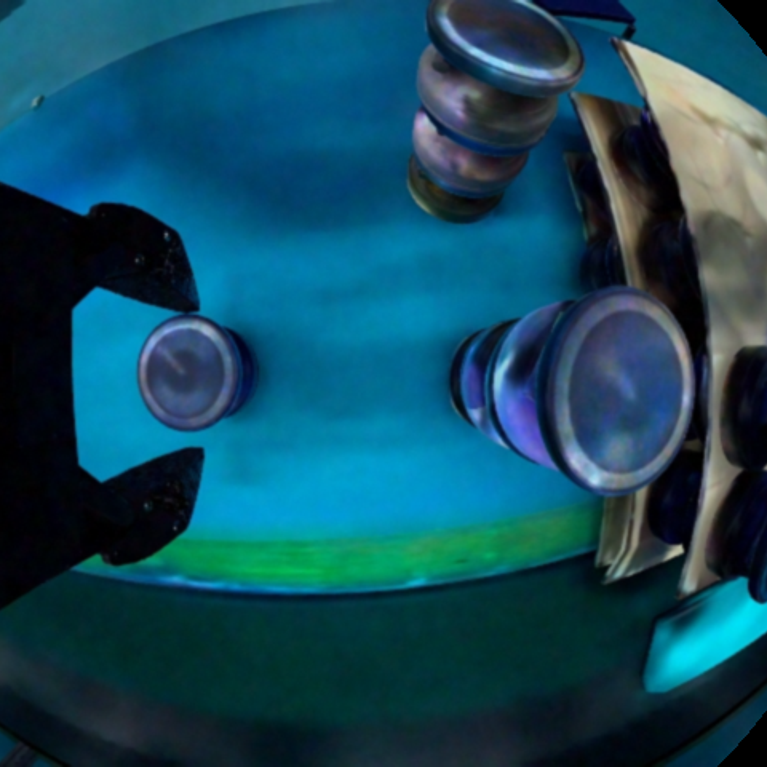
For a straight-on approach to the point at (443, 250), shift the end effector 13.9 cm to the right and 7.7 cm up.
The point at (192, 66) is located 26.9 cm from the end effector's fingertips.
The point at (320, 403) is located 7.1 cm from the end effector's fingertips.
Measured along the approach axis, the fingertips are short of the point at (443, 250) by 2.4 cm.
